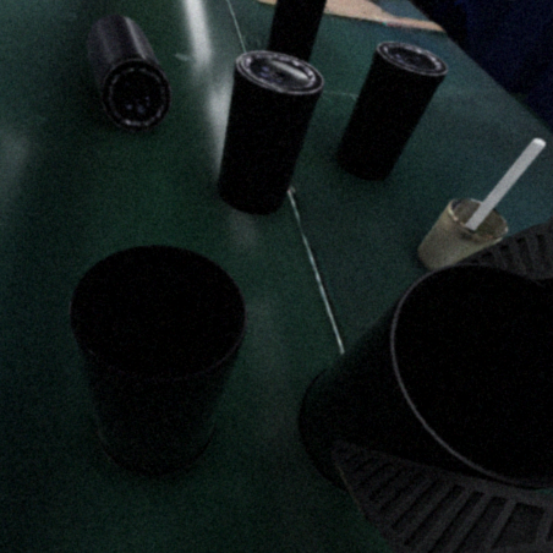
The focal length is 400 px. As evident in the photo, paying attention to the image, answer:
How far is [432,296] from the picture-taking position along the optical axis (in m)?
0.14

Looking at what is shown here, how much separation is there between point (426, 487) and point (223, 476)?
127 mm

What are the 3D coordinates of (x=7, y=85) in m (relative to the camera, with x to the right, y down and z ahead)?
(-0.265, -0.183, 0.391)

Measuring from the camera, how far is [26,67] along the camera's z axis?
1.382 feet

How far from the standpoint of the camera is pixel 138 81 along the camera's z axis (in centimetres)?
35.9

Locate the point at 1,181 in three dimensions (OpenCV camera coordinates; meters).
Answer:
(-0.213, -0.071, 0.298)

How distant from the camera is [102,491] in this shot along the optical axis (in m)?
0.17

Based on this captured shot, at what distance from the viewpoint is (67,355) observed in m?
0.21

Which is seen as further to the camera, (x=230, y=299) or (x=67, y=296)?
(x=67, y=296)

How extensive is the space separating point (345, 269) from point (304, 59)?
1.229 ft

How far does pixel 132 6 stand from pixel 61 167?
0.40 m

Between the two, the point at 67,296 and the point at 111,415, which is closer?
the point at 111,415

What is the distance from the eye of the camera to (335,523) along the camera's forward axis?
0.19 metres

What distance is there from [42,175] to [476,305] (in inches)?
12.63

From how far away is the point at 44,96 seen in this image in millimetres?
393

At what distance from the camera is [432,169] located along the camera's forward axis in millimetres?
476
